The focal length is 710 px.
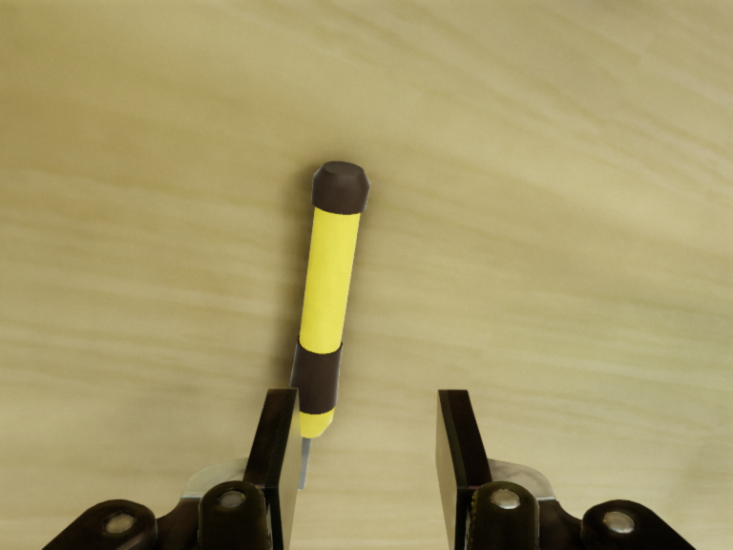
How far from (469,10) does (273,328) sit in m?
0.096

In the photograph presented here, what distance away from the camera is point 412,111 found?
0.581 feet

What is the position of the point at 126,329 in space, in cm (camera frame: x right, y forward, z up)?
(-5.9, 17.5, -1.4)

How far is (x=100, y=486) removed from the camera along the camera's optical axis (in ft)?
0.640

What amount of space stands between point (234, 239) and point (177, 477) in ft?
0.253

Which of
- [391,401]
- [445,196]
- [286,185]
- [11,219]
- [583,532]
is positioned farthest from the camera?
[391,401]

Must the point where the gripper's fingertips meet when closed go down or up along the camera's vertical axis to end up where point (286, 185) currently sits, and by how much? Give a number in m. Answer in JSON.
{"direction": "up", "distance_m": 0.058}

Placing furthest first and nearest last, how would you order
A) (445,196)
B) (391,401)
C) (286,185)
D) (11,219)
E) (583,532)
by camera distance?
1. (391,401)
2. (445,196)
3. (286,185)
4. (11,219)
5. (583,532)

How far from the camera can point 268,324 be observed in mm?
191

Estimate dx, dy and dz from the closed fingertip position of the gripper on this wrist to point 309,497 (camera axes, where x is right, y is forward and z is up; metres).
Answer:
(-0.019, 0.057, -0.036)

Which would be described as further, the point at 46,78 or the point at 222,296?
the point at 222,296

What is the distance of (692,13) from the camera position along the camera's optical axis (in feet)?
0.647

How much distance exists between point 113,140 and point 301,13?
4.9 cm

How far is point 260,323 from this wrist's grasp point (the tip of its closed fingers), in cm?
4.1

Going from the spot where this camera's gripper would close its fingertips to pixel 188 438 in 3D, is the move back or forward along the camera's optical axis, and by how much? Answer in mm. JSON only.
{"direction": "forward", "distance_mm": 26}

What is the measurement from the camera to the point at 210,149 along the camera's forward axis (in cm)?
16.1

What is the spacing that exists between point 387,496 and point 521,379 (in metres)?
0.062

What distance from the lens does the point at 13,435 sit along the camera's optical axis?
177 millimetres

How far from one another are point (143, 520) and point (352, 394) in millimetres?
101

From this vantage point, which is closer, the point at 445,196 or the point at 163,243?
the point at 163,243

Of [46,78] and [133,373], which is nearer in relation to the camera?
[46,78]

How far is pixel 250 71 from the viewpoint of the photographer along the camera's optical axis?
15.6 centimetres

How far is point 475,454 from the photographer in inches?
5.65

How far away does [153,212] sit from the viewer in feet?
0.535

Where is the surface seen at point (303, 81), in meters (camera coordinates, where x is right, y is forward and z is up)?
(-0.015, 0.162, 0.044)

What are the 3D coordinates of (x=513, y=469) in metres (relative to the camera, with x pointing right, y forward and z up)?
(0.030, 0.144, -0.040)

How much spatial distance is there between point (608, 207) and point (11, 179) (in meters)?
0.167
